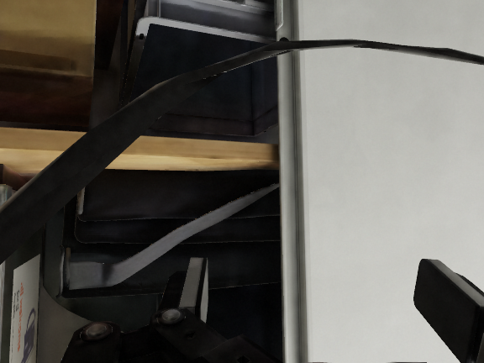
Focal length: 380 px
Viewed through the wrist-mounted camera, pixel (402,322) is displaced vertically from the gripper's boresight by 22.9 cm down.
The left/right gap between the gripper fingers and pixel (246,153) measures 1.5 cm left.
Only counting the approach direction, pixel (402,322) is forward of the fingertip plane by 28.6 cm.
Along the tool axis, pixel (336,168) sits beyond the tool tip by 32.6 cm.
